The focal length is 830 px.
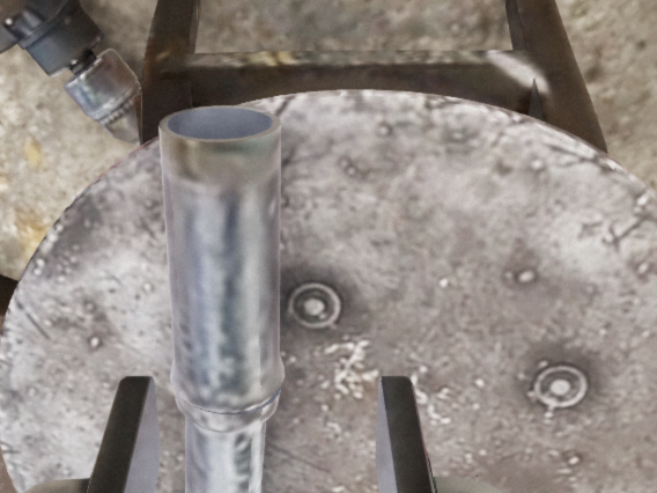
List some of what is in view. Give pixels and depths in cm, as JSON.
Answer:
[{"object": "silver hammer", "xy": [208, 148], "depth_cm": 18.9}]

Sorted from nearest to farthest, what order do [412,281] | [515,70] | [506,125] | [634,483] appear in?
[506,125], [412,281], [634,483], [515,70]

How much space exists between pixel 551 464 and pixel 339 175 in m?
0.12

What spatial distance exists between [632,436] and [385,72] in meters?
0.17

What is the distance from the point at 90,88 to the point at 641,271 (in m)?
0.32

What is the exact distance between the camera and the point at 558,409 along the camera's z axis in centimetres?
25.5

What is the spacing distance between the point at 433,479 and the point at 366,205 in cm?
10.1

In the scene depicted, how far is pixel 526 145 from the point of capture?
21.6cm

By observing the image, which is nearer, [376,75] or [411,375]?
[411,375]

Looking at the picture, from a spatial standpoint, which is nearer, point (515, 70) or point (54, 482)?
point (54, 482)

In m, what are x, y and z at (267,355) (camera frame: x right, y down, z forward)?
(-0.016, 0.029, 0.219)

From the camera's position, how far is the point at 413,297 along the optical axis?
9.37 inches

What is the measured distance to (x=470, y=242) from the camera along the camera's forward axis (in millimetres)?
230

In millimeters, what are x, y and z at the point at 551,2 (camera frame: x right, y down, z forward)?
(108, -118, 410)

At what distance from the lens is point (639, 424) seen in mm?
257

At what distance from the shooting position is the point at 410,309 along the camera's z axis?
9.44 inches

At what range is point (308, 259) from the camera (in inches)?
9.17

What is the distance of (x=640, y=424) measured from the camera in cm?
25.7
